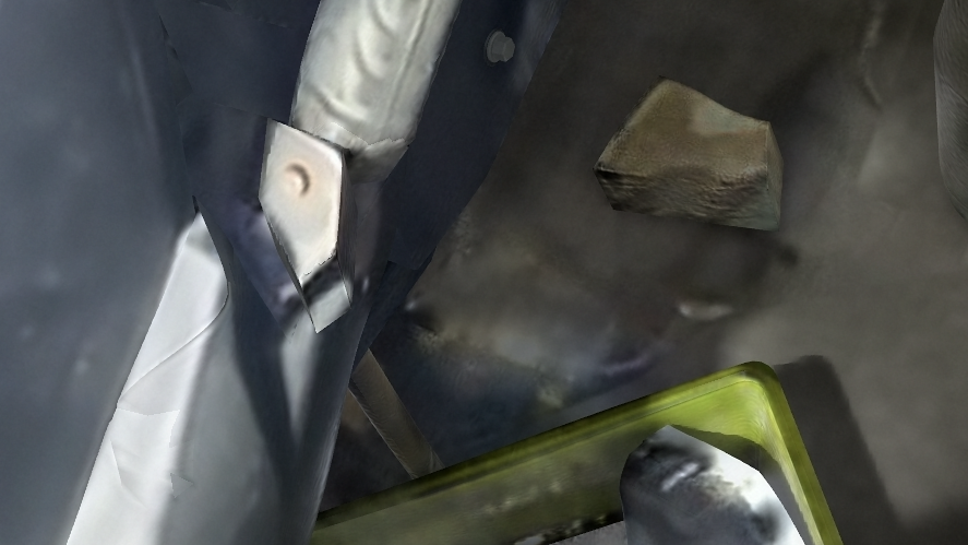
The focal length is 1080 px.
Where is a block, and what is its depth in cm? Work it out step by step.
Location: (714, 174)
Edge pixels: (611, 139), (783, 163)
Size in the image = √((783 - 611)² + (163 - 139)²) = 174 px
Physical size ≈ 13.7 cm
Distance = focal length · physical size / size in the image = 1080 · 13.7 / 174 = 85.0 cm
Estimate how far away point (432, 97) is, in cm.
39.4
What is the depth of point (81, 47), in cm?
25.2
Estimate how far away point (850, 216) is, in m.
0.83
